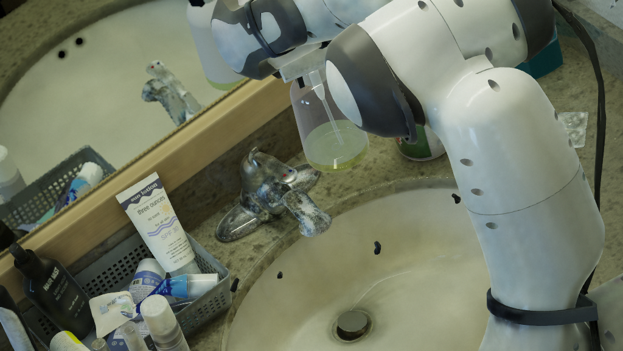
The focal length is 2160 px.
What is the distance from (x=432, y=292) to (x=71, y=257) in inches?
18.65

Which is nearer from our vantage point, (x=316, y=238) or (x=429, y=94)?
(x=429, y=94)

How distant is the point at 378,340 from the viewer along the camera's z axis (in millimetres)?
2775

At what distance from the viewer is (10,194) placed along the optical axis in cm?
258.3

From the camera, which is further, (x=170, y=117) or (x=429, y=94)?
(x=170, y=117)

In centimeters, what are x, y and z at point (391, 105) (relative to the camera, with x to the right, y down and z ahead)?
(7.1, -6.2, 191.1)

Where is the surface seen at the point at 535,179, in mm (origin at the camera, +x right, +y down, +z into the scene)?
(195, 3, 1883)

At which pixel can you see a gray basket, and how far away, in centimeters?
[222, 303], 267.5 centimeters

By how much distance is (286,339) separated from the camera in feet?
9.165

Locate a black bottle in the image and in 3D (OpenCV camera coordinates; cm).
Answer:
(52, 294), at (-31.4, 14.4, 262.2)

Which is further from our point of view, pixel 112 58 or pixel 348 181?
pixel 348 181

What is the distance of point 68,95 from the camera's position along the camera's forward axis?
2563 mm

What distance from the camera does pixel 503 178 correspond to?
1882 mm

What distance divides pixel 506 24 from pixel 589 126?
823 millimetres

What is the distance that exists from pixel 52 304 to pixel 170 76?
1.026 ft

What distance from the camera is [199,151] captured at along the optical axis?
2.716 metres

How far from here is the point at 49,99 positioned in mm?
2548

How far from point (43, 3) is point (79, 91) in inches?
5.47

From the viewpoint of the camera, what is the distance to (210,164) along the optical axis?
8.982 ft
